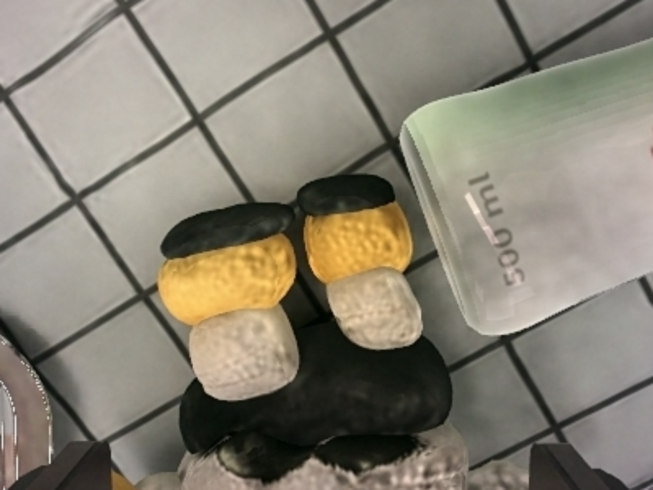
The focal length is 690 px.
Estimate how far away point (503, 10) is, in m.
0.196
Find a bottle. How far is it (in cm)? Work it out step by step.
Location: (506, 159)
Edge pixels: (566, 63), (634, 280)
Span in the image = √((634 − 566)² + (280 − 63)²) = 227 px
Real span ≈ 5.4 cm
Distance = focal length × real span / span in the image = 690 × 5.4 / 227 = 16.4 cm
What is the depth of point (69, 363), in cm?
22.8
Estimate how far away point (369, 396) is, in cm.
17.6
